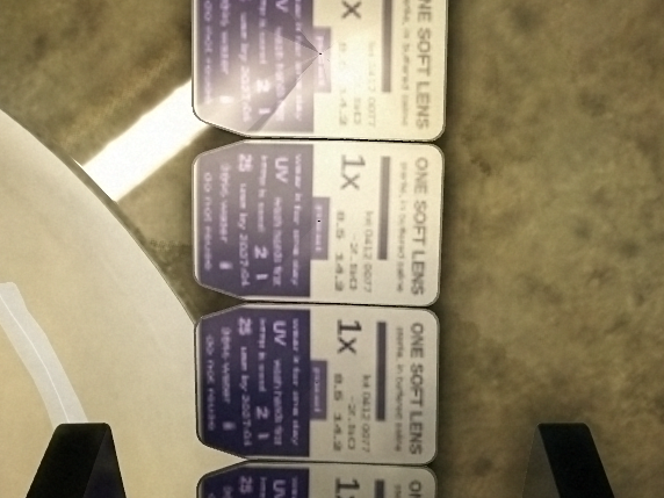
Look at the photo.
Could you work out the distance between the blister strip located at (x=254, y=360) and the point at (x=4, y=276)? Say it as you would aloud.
One hundred sixty-nine millimetres
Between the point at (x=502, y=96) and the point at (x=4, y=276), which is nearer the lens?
The point at (x=502, y=96)
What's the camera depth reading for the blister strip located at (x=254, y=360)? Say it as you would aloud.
One hundred forty millimetres
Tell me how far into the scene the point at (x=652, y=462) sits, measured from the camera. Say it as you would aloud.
One hundred forty-nine millimetres
